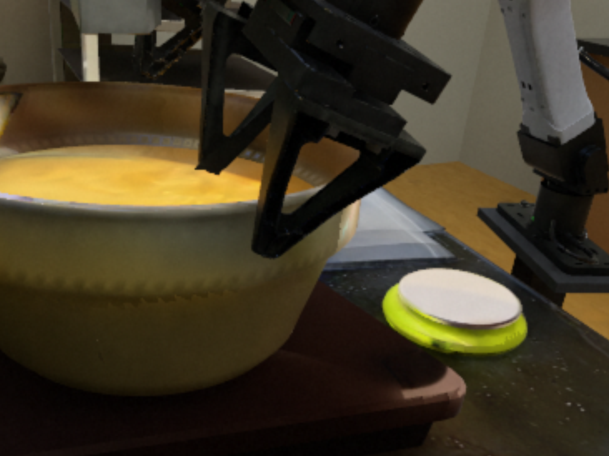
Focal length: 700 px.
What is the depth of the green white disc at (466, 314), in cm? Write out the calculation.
Real size ≈ 13.5 cm
Endpoints: (386, 294), (527, 330)
Size in the image = sqrt((527 - 386)^2 + (330 - 294)^2) = 146 px
Depth = focal length * real size / size in the image = 700 * 13.5 / 146 = 64.7 cm
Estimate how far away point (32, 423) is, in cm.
41.9
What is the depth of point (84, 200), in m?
0.47
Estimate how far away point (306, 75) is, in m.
0.24
